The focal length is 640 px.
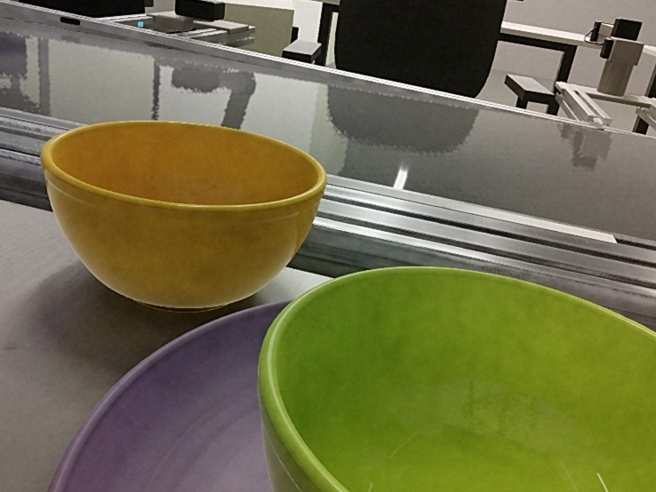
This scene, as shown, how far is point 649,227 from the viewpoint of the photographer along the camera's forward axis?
462 mm

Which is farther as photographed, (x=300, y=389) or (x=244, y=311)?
(x=244, y=311)

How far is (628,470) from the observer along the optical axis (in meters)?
0.17

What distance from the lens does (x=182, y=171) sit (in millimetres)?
313

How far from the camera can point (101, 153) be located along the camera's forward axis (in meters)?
0.29

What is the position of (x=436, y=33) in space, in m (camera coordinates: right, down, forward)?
(0.305, -0.601, 1.818)

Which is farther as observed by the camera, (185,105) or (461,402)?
(185,105)

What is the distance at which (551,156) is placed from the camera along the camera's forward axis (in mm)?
624

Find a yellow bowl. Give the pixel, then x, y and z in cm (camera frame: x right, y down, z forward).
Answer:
[220,233], at (-3.7, -0.4, 21.9)

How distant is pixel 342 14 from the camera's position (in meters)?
1.82

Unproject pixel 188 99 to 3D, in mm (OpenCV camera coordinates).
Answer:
(-134, -140, 616)

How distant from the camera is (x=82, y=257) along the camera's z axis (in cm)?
24.0

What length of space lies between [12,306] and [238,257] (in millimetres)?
94

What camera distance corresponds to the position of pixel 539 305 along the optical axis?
0.18m

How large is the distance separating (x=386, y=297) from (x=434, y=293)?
0.60 inches

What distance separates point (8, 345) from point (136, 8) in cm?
191.9

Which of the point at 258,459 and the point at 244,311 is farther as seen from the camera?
the point at 244,311
